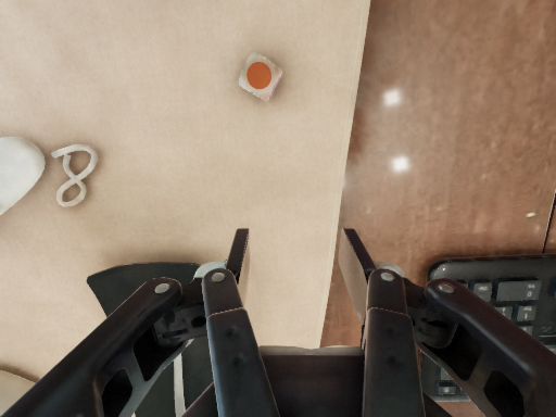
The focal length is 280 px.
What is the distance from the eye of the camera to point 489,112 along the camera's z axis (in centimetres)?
19.5

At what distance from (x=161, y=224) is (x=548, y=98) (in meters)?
0.297

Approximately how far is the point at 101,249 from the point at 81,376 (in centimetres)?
19.1

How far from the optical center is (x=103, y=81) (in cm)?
18.8

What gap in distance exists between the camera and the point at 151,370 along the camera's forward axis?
0.299 ft

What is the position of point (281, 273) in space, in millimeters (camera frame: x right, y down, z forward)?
(3, 55, 232)

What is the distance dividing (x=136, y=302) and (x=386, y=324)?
0.251ft

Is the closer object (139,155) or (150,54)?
(150,54)

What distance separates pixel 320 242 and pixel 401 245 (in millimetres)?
69

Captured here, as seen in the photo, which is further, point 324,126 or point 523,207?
point 523,207

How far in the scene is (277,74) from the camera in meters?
0.165

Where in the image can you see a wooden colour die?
(257, 74)

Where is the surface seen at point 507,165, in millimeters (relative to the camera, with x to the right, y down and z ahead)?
(173, -32, 207)

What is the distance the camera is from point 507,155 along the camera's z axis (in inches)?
8.05

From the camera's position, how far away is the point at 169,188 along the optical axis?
0.211 m

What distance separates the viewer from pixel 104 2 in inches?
6.80

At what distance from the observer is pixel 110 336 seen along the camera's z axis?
0.077 m

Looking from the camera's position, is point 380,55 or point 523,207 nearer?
point 380,55
